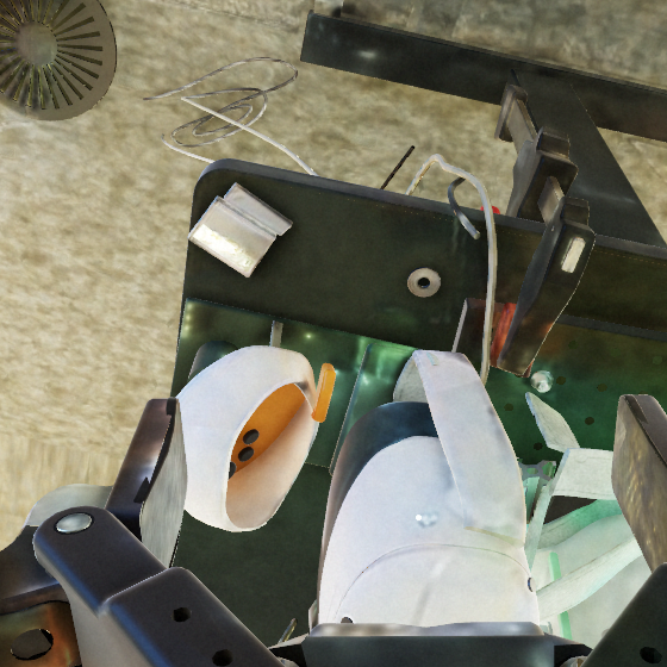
The remaining forward travel before the fingers are even with the washer is 29.4 centimeters.
To center the white rounded shell located at (230, 479) on the tool axis, the gripper moves 7.5 centimeters to the left and 17.6 centimeters down.
Ignoring sideways offset, the white rounded shell located at (230, 479) is ahead of the fingertips along the tool axis by 22.4 centimeters.
To grasp the washer, the jaws have to slide right.
Straight-line range from the fingertips to the cord located at (411, 189): 42.0 centimeters.
The straight-line distance between the gripper tips and the spot at pixel (343, 468) is 22.5 centimeters.
